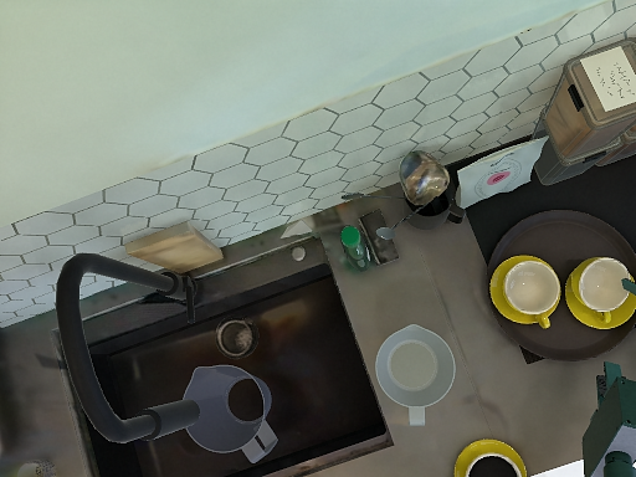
Quick one: the round brown tray located at column 581, row 241 or the black sink located at column 116, row 401, which is farther out from the camera? Tell me briefly.
Answer:
The black sink is the farther one.
Which has the larger depth value, the yellow cup located at column 586, row 281 or the spot at pixel column 219, row 475? Tell me briefly.
Answer:
The spot at pixel column 219, row 475 is further.
The plastic measuring pitcher located at column 396, row 373 or the spot at pixel column 609, row 440: which one is nearer the camera? Tell me briefly.
Answer:
Looks like the spot at pixel column 609, row 440.
Give me the range from the camera to the spot at pixel column 160, row 244. Tell me briefly.
Answer:
It's roughly 1.04 meters from the lens.
